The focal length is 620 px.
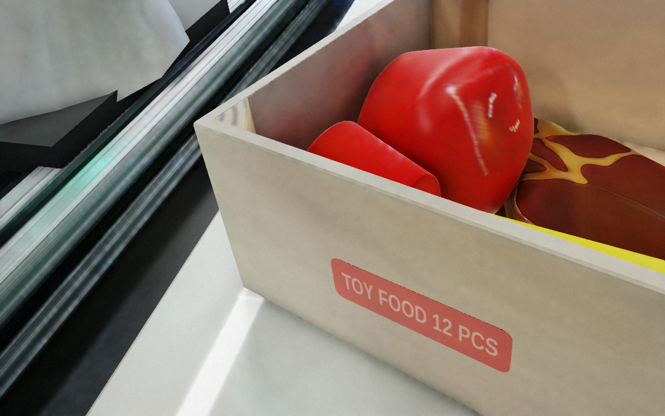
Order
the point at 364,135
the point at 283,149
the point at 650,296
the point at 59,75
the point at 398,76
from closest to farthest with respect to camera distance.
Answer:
the point at 650,296 → the point at 283,149 → the point at 364,135 → the point at 398,76 → the point at 59,75

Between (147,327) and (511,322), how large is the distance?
0.113 meters

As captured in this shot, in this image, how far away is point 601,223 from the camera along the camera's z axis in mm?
180

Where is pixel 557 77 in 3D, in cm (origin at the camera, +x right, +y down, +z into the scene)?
(8.3, -4.8, 22.8)

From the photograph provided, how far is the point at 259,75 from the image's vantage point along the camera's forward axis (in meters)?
0.389

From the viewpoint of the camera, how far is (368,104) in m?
0.197

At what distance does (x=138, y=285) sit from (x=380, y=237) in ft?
0.524

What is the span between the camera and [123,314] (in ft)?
0.825

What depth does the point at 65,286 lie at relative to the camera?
24.8 centimetres

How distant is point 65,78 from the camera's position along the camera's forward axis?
28.7 centimetres

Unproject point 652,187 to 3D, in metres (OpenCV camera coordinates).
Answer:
(0.099, -0.006, 0.190)

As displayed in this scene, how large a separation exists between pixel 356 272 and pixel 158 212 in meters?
0.177

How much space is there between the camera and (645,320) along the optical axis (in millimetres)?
104

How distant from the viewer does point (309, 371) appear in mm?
169

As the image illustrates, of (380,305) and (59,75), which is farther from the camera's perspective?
(59,75)

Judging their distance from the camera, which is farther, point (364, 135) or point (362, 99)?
point (362, 99)

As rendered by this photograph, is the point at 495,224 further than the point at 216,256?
No

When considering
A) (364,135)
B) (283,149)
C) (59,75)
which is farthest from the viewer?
(59,75)

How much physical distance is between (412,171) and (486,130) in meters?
0.031

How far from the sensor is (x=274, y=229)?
16.3 cm

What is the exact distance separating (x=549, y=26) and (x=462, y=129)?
0.241ft

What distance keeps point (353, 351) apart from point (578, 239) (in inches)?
2.64

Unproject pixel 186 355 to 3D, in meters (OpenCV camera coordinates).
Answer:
(-0.042, 0.043, 0.179)
